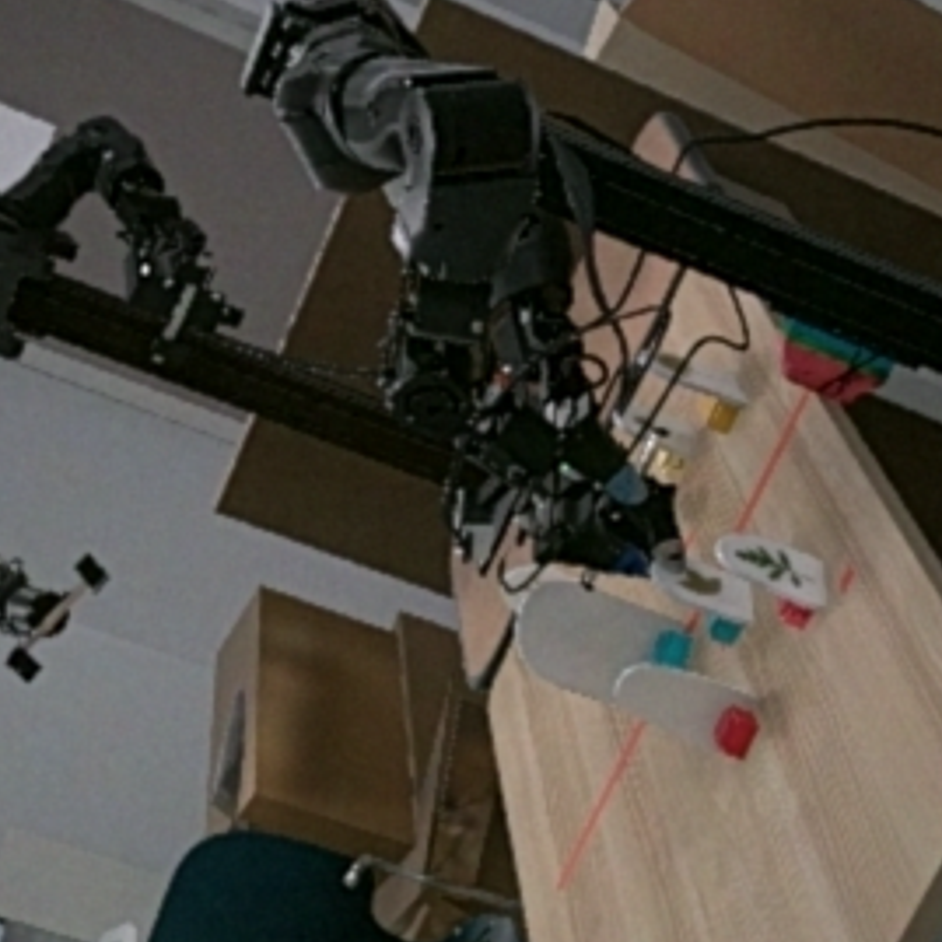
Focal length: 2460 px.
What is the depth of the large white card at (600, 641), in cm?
220.7
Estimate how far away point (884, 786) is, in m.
1.697
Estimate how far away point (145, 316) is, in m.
2.894
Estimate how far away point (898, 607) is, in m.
1.782
